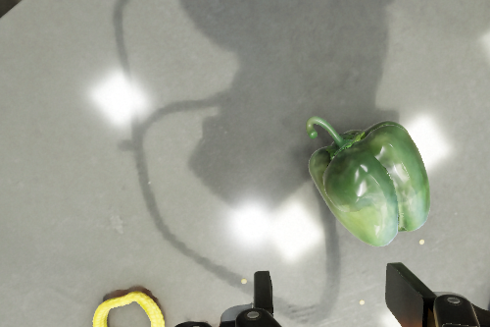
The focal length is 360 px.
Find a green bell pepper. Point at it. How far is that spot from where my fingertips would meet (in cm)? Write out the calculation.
Where the fingertips would meet: at (327, 283), depth ≈ 17.1 cm
Green bell pepper: at (362, 192), depth ≈ 24.2 cm
Ahead = object depth − fingertip depth = 24.2 − 17.1 = 7.1 cm
Right of the fingertips ≈ 3.3 cm
Down from the fingertips ≈ -4.6 cm
Straight-line distance = √(ahead² + right² + down²) = √(7.1² + 3.3² + (-4.6)²) = 9.1 cm
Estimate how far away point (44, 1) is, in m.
0.274
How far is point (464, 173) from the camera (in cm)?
32.5
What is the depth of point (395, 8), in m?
0.292
